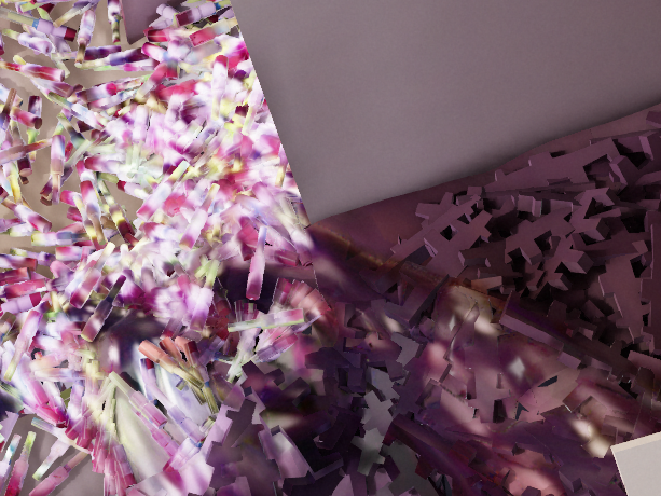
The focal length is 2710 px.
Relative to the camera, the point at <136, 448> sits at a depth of 6.6 feet.
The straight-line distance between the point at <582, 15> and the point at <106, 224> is 1.4 feet.
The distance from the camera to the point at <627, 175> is 6.5 feet.
